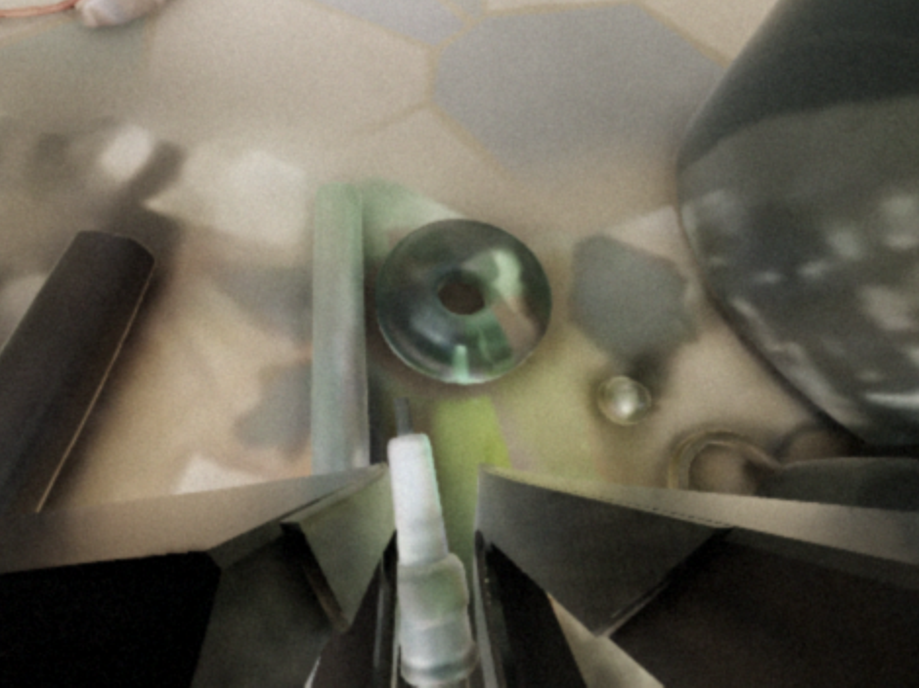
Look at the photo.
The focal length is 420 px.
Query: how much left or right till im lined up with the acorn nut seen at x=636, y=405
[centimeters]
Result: right: 4.9 cm
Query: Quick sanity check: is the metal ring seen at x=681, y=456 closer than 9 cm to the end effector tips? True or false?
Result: true
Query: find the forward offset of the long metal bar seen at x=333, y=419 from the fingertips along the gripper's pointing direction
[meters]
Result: 0.018 m
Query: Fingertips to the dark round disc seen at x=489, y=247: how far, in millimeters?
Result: 64 mm
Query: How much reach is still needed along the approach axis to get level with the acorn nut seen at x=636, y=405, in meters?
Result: 0.023 m
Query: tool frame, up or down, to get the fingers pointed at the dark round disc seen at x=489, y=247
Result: up
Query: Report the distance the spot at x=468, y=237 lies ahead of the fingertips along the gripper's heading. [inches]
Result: 1.5 in
